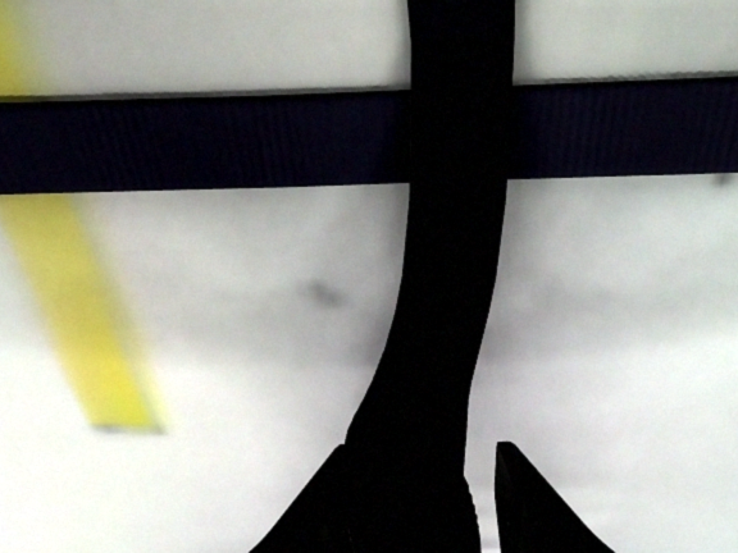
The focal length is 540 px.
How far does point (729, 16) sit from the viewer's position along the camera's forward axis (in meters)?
0.082

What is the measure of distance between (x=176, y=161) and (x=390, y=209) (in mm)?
39

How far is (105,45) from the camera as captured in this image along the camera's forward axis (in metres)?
0.091

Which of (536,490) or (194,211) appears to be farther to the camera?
(194,211)

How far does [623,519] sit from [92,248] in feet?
0.502

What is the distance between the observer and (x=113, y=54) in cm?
9.2

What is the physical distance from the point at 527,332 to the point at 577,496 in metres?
0.060

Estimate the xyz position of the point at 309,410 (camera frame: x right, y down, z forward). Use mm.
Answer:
(-14, 33, 132)

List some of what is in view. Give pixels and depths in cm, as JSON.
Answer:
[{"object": "black strap", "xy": [452, 51], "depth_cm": 8.5}]

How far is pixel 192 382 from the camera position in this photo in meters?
0.129

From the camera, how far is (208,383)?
5.10 inches

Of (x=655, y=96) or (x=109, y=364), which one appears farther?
(x=109, y=364)

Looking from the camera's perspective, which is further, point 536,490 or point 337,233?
point 337,233

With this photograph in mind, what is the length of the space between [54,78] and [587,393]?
0.126m

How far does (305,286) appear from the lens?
11.4cm

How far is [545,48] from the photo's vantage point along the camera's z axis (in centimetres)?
8.7

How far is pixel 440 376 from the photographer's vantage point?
9.8 centimetres

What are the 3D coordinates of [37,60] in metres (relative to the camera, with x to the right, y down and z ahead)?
(-0.055, -0.036, 0.093)
